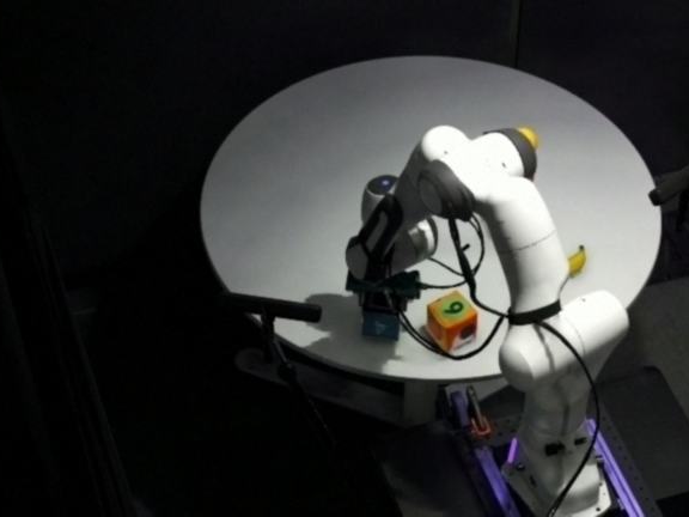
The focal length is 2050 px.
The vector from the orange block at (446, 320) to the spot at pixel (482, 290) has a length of 0.19 m.
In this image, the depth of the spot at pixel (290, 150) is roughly 4.57 m.
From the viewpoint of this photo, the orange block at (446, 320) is 4.11 m away.
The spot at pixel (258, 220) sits 4.41 m from the camera.
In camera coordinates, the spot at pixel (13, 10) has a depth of 4.47 m.
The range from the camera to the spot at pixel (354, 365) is 4.13 m.
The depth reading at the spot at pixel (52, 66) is 4.62 m.
